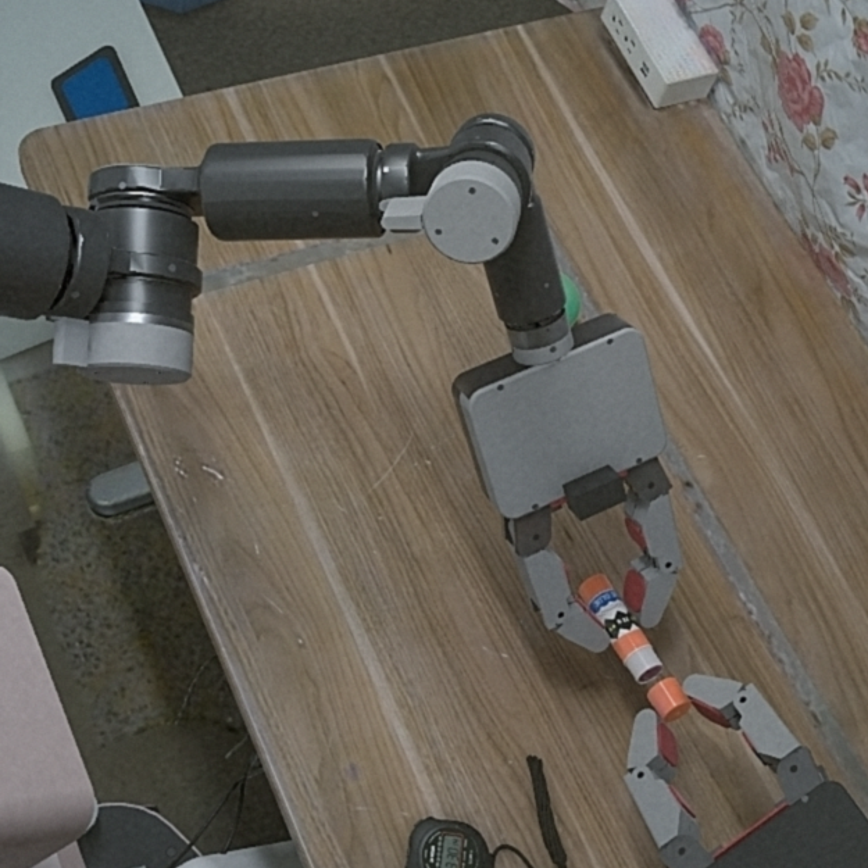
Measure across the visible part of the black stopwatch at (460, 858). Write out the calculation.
True span ≈ 7.1 cm
Edge pixels: (407, 853), (494, 862)
Span in pixels = √((494 - 407)² + (862 - 853)²) = 87 px
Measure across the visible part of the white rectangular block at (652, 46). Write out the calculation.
True span ≈ 8.2 cm
Edge pixels: (626, 63), (689, 25)
Span in pixels = √((689 - 626)² + (63 - 25)²) = 74 px
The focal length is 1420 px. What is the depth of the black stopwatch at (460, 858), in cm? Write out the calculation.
Distance = focal length · true span / span in pixels = 1420 · 7.1 / 87 = 115.9 cm
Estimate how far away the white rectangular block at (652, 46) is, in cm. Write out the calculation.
Distance = focal length · true span / span in pixels = 1420 · 8.2 / 74 = 157.4 cm
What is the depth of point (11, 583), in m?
0.516
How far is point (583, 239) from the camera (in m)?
1.485
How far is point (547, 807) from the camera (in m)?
1.191
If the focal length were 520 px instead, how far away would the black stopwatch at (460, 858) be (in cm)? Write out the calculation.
Distance = focal length · true span / span in pixels = 520 · 7.1 / 87 = 42.4 cm
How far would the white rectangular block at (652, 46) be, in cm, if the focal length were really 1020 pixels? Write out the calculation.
Distance = focal length · true span / span in pixels = 1020 · 8.2 / 74 = 113.0 cm
